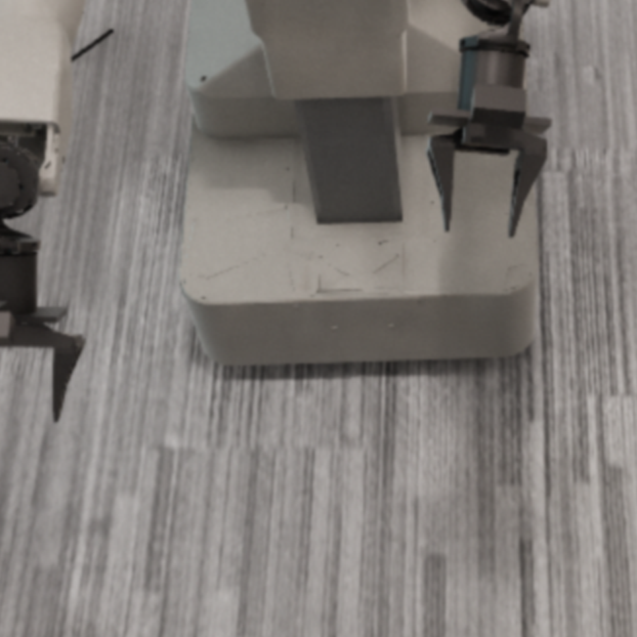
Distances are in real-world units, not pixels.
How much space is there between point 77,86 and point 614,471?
1.136 m

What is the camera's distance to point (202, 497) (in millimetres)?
2192

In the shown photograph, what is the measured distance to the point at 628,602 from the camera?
2046 mm

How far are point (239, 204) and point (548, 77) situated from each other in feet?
2.191

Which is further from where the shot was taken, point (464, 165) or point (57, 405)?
point (464, 165)

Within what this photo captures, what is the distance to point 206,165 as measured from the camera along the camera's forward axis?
7.139ft

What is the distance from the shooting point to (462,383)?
2235 mm

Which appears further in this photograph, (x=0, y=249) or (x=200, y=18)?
(x=200, y=18)

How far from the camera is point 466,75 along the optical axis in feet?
4.112

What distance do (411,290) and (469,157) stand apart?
0.236m

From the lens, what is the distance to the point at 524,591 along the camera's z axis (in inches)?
81.53

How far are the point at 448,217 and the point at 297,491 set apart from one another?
993 mm

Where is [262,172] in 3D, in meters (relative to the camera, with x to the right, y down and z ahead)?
(-0.080, -0.211, 2.159)

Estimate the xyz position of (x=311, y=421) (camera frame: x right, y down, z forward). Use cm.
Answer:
(-0.9, 15.2, 223.2)

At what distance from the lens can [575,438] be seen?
2.172 m

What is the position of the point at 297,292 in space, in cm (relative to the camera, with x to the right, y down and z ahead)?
(-2.7, -3.7, 205.8)

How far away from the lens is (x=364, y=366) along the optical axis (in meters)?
2.267

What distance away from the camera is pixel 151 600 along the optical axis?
83.67 inches

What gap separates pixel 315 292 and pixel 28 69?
74.3 cm

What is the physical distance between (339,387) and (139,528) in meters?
0.353
